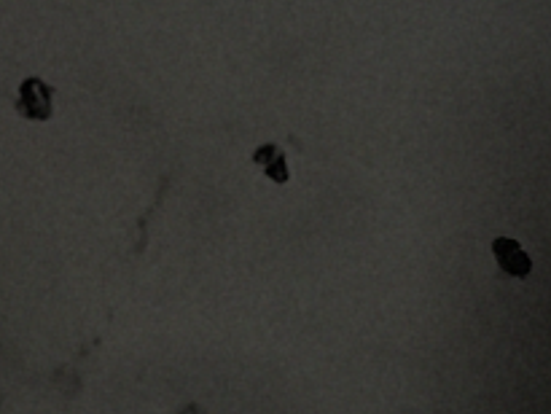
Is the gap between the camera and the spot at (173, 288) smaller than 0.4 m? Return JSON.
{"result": true}
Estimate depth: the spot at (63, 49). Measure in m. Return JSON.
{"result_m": 0.235}
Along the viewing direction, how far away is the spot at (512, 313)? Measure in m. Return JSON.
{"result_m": 0.205}
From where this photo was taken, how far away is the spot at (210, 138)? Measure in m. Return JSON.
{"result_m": 0.225}
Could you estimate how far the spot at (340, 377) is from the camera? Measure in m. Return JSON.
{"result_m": 0.210}
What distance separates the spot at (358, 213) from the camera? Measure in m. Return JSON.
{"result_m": 0.216}
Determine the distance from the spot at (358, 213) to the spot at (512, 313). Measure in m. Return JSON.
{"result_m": 0.049}
